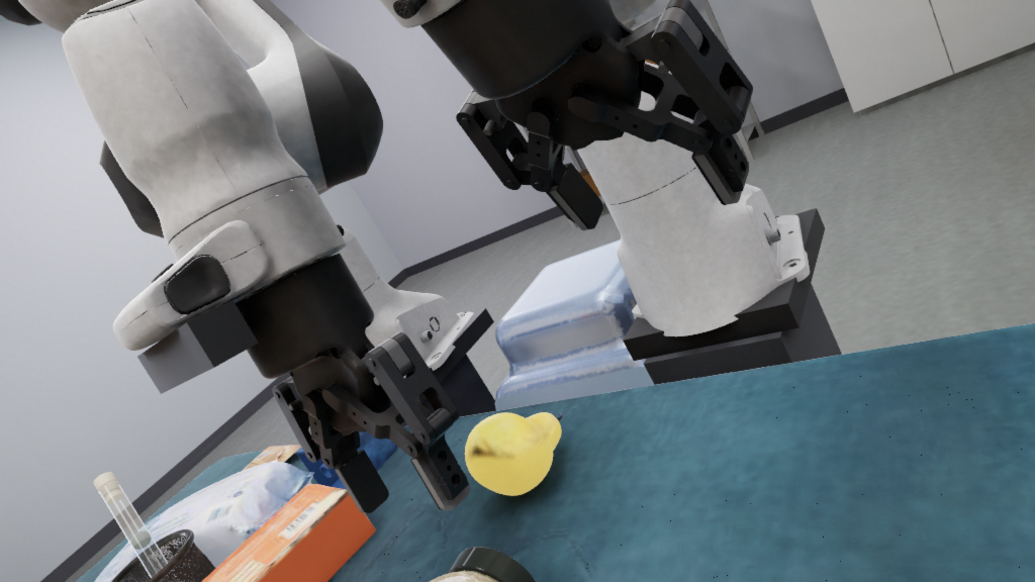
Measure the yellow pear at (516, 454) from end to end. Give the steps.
True size ≈ 7.5 cm
Endpoints: (464, 454), (552, 454)
Size in pixels = 552 - 464 = 88 px
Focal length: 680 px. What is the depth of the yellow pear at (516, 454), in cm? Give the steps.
Distance from the camera = focal length · true size / size in pixels = 680 · 7.5 / 88 = 58.0 cm
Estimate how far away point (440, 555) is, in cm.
56.7
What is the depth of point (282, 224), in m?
0.37
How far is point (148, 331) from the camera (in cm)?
33.4
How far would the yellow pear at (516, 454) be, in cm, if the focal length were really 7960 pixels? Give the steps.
Distance from the camera = focal length · true size / size in pixels = 7960 · 7.5 / 88 = 678.4 cm
